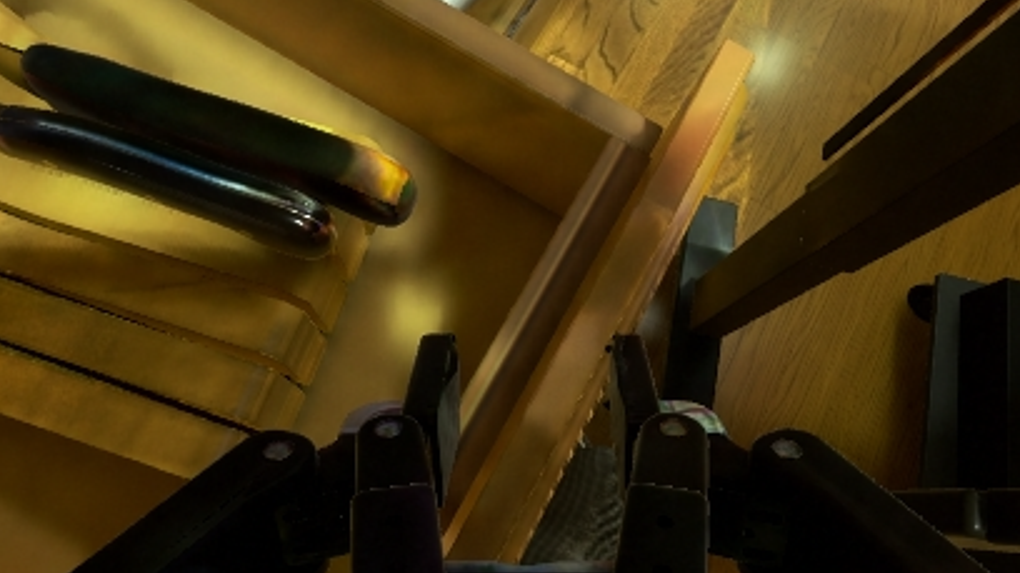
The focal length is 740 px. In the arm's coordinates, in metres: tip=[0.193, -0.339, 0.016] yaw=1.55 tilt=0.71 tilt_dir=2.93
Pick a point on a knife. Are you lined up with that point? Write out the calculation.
Knife: pixel (296, 228)
Going straight down, the gripper lands at: (508, 397)
Offset right in the picture ≈ -0.068 m
Offset up in the picture ≈ 0.053 m
Picture right, in the arm's axes = (cos(yaw), sin(yaw)) = (cos(1.55), sin(1.55)) = (0.021, 1.000)
Picture up, in the arm's axes = (-sin(yaw), cos(yaw)) = (-1.000, 0.021)
Move = offset right × picture right + offset up × picture up = -0.068 × (0.021, 1.000) + 0.053 × (-1.000, 0.021) = (-0.054, -0.067) m
New position = tip + move = (0.193, -0.339) + (-0.054, -0.067) = (0.139, -0.406) m
Length of the move = √((-0.054)² + (-0.067)²) = 0.086 m
Lined up (within 0.02 m)? 0.086 ≥ 0.02, so no
